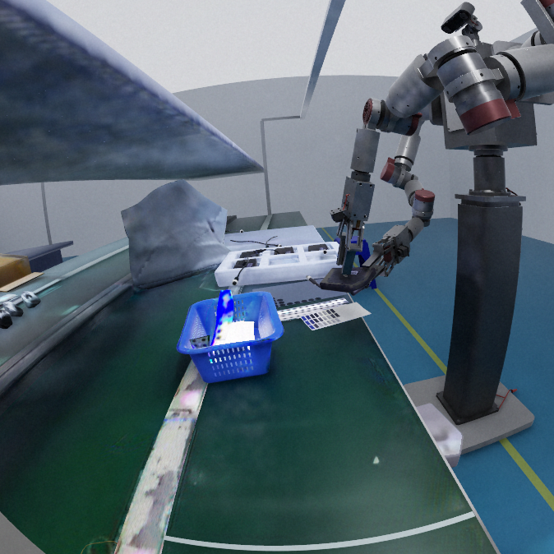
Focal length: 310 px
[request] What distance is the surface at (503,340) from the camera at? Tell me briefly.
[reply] Somewhere near 790 millimeters.
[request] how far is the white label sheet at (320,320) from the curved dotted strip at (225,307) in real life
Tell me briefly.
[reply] About 228 millimeters apart.
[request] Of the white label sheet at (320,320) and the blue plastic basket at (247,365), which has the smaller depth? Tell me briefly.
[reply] The closer one is the blue plastic basket.
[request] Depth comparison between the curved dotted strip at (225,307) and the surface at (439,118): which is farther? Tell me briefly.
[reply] The surface at (439,118) is the farther one.
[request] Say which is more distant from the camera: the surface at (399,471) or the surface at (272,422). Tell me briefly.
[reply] I'd go with the surface at (272,422).
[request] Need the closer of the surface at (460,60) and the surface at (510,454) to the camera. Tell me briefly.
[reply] Closer: the surface at (460,60)
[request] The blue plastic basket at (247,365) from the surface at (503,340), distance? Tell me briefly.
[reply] approx 816 millimeters
